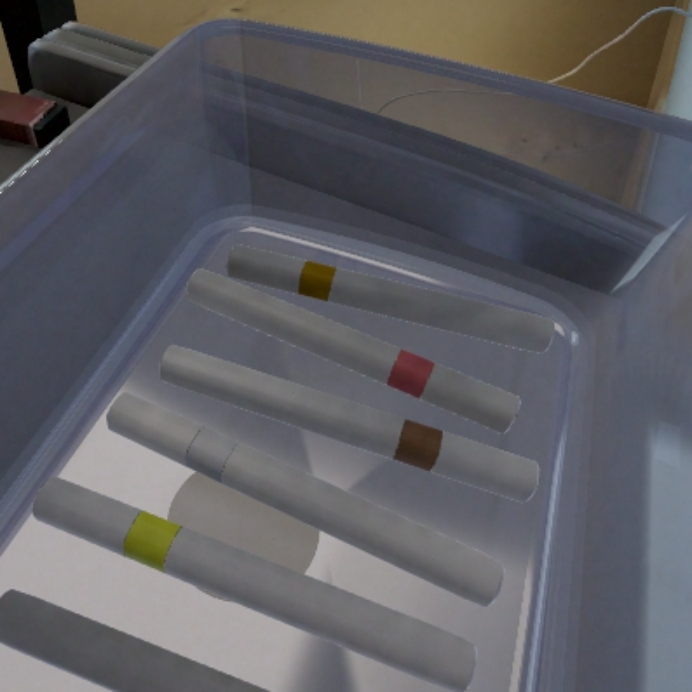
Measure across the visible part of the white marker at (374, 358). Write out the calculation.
Actual size ≈ 8.6 cm
Edges: (275, 317), (515, 417)
Size in pixels = √((515 - 275)² + (417 - 317)²) = 260 px
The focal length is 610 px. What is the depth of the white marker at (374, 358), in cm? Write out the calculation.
Distance = focal length · actual size / size in pixels = 610 · 8.6 / 260 = 20.2 cm
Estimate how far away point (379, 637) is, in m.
0.15
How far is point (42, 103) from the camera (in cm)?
32.9
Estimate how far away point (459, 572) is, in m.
0.16
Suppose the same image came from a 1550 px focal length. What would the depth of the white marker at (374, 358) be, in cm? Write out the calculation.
Distance = focal length · actual size / size in pixels = 1550 · 8.6 / 260 = 51.3 cm
